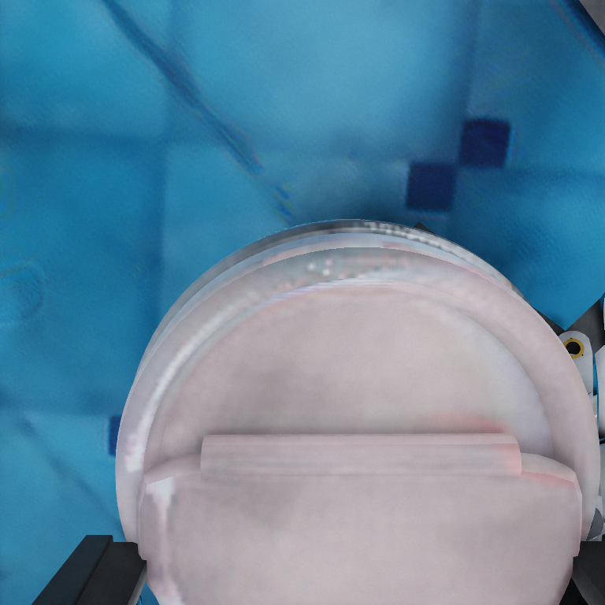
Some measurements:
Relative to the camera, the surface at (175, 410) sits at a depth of 0.098 m.
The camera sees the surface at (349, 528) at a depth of 0.093 m.
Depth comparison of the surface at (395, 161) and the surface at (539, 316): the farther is the surface at (395, 161).
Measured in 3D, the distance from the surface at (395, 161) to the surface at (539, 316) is 0.148 m.
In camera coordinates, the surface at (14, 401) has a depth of 0.249 m.
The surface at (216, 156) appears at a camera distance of 0.230 m.
